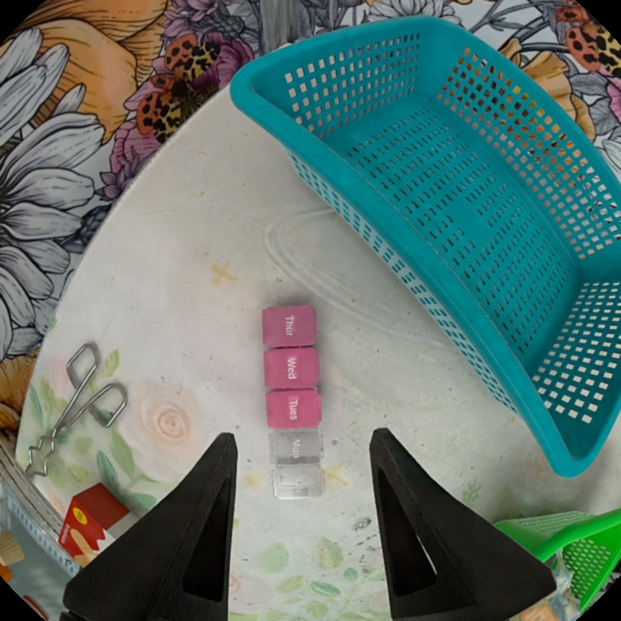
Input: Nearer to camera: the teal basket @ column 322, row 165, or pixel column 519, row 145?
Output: teal basket @ column 322, row 165
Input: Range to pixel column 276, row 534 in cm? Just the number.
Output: 18.9
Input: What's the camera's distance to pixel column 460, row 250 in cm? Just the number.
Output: 22.0
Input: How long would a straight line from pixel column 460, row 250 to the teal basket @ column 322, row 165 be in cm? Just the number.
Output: 16.3
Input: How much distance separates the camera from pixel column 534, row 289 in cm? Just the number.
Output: 21.7
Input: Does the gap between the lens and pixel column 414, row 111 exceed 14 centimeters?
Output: Yep.
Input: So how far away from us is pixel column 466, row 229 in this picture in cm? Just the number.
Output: 22.3
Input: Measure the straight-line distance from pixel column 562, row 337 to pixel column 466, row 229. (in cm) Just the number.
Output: 16.4
